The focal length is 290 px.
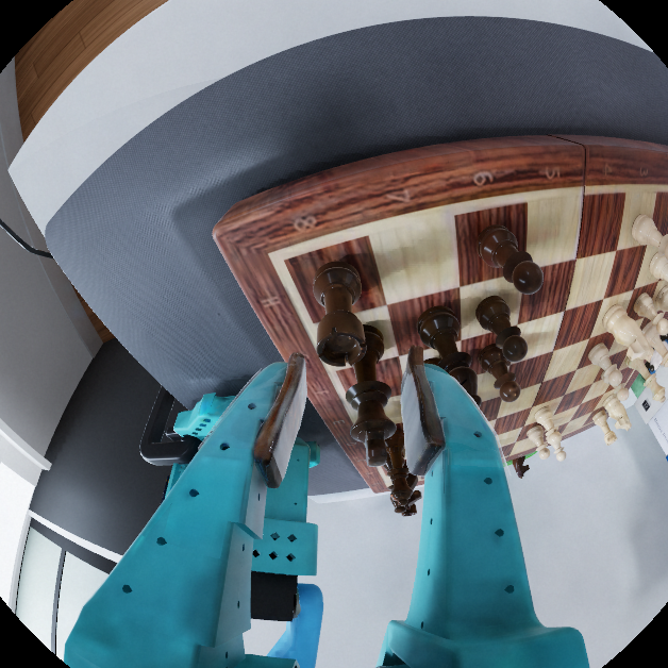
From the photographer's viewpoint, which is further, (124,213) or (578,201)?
(124,213)

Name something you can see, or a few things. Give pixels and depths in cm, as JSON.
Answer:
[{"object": "dark brown rook", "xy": [346, 330], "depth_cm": 7.4}, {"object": "white pawn", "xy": [597, 353], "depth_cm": 13.1}, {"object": "black pawn", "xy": [506, 379], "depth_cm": 11.6}]

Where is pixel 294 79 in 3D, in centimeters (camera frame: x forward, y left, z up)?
(7.7, 1.4, 9.1)

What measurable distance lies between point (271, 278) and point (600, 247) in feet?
0.48

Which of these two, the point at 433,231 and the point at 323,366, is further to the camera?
the point at 323,366

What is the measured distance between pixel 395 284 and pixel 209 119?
9.7 cm

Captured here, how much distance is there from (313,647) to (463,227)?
20.1cm

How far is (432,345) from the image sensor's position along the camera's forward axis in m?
0.11

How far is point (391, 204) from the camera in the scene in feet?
0.28

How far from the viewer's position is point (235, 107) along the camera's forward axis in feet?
0.27

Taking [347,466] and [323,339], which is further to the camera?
[347,466]

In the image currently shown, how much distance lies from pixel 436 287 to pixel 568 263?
0.07 metres

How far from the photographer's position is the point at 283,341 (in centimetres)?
12.3

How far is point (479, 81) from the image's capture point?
74mm

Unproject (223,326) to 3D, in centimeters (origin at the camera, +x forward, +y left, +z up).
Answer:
(15.2, 6.0, 0.4)

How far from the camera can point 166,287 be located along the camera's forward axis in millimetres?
134

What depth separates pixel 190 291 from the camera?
136 millimetres

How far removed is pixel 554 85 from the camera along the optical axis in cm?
6.7
